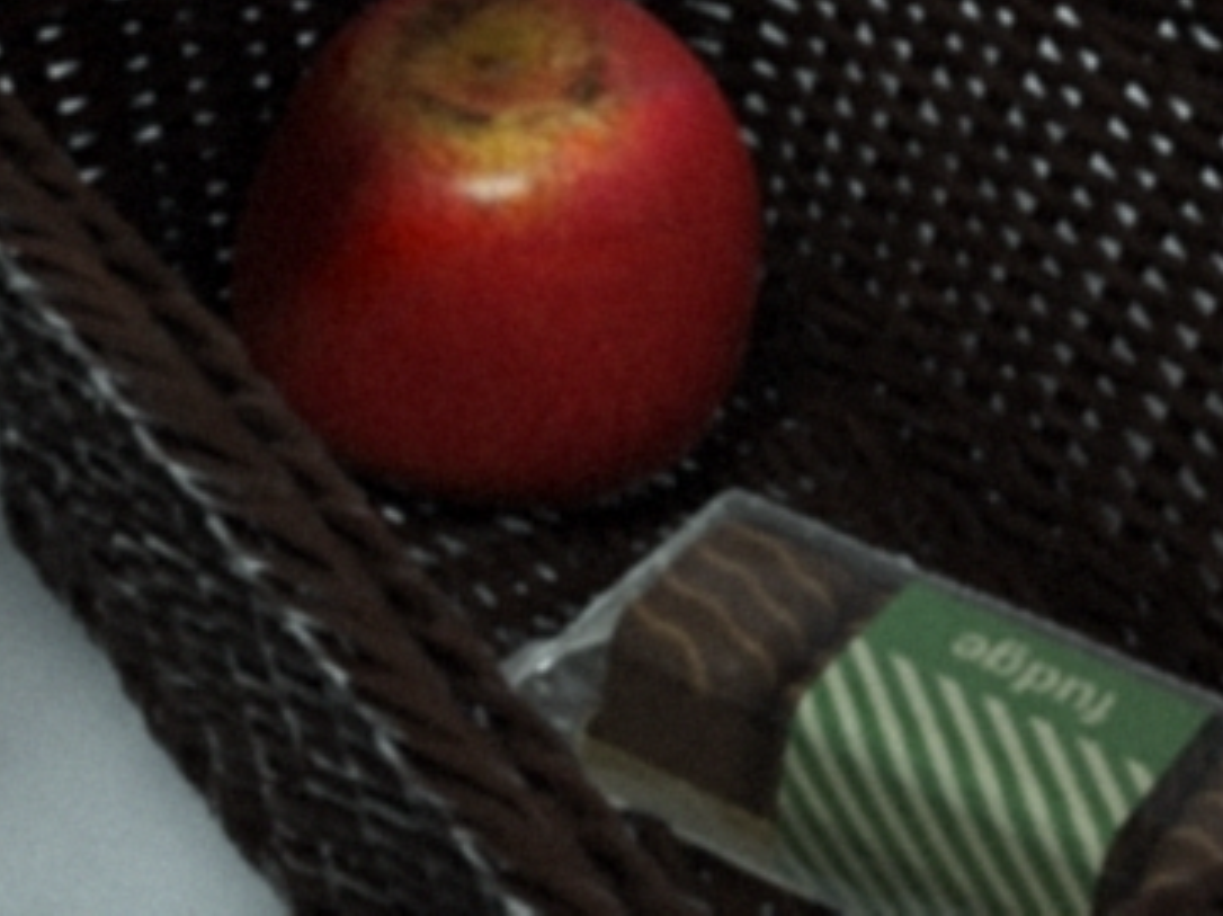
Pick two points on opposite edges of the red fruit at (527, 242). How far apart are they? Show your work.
Physical span: about 7.7 cm
Edge pixels: (257, 175), (756, 299)
Span in pixels = sqrt((756 - 257)^2 + (299 - 175)^2) = 514 px
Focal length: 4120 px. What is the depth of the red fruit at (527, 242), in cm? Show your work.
Distance = focal length * physical span / span in pixels = 4120 * 7.7 / 514 = 61.7 cm
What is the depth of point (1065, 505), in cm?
61.7
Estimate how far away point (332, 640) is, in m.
0.463
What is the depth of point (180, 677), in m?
0.580
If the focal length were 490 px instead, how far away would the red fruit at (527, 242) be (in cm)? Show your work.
Distance = focal length * physical span / span in pixels = 490 * 7.7 / 514 = 7.3 cm
